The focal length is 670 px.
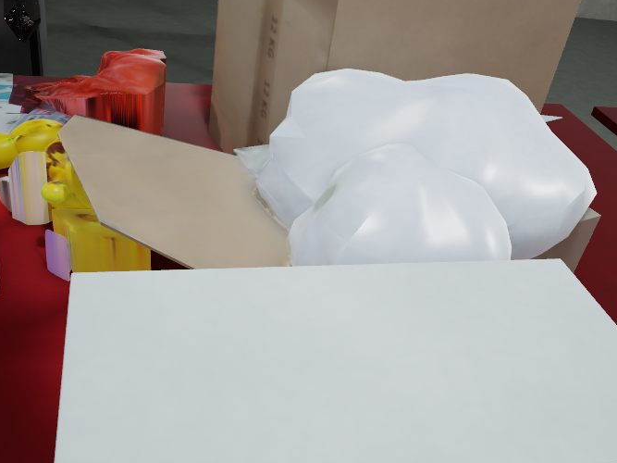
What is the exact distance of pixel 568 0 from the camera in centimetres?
107.3

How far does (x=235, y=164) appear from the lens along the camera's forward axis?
87.9 centimetres

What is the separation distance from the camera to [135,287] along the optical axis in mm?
472

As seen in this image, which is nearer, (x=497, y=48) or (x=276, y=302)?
(x=276, y=302)

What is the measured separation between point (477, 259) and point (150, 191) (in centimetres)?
39.9

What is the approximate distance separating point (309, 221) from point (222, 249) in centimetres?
10.1

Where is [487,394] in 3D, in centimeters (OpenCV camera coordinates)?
(11.6, 10.6, 43.3)

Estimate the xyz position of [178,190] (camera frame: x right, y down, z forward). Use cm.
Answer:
(-15.4, -4.9, 81.3)

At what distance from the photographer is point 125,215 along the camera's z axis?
757 millimetres

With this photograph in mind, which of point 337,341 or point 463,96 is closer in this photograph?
point 337,341

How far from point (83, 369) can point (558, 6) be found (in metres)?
0.96

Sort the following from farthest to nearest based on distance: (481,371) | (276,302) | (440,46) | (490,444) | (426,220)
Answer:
1. (440,46)
2. (426,220)
3. (276,302)
4. (481,371)
5. (490,444)

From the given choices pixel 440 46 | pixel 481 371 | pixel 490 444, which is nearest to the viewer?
pixel 490 444

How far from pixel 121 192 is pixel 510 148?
1.504ft

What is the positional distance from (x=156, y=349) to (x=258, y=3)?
2.442 feet

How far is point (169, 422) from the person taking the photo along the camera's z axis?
0.38 metres

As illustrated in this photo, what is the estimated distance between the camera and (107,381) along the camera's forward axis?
1.312 ft

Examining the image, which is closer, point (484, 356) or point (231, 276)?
point (484, 356)

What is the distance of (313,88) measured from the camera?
0.85 metres

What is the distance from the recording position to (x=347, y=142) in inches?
30.39

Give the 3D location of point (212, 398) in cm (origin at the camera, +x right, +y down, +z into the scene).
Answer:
(-5.6, 9.8, 40.0)

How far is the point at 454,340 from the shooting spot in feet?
1.55

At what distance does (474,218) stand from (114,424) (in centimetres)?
38.3
